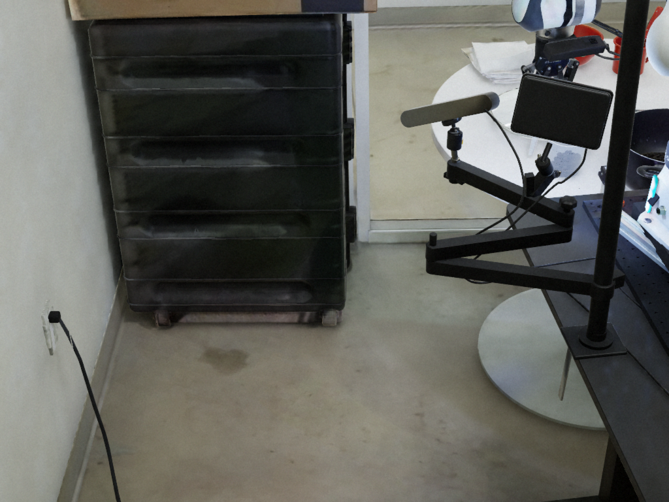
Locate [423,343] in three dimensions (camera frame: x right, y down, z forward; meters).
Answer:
(0.249, 0.259, 2.973)

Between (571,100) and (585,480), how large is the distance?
120.4 cm

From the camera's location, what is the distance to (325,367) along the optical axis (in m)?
2.90

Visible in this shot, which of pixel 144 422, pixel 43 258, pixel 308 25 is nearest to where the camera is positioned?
pixel 43 258

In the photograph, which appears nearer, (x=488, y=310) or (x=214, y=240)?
(x=214, y=240)

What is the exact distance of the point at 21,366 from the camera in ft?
7.13

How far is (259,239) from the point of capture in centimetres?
289.1

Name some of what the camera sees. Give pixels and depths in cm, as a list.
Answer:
- folded white cloth (506, 53): 270.5 cm

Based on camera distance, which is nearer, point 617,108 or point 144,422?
point 617,108

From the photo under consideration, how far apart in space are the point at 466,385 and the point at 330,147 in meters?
0.73

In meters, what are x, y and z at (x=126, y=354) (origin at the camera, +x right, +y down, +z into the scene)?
(-0.580, 0.289, 2.964)

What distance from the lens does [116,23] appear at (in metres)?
2.58

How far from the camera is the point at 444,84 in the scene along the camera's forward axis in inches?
104.98

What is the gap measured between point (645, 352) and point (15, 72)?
4.428ft

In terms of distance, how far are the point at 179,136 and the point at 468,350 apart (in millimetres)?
980

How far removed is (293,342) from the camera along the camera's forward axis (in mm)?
2988

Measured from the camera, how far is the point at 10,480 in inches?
82.20

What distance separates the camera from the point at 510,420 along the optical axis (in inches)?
106.95
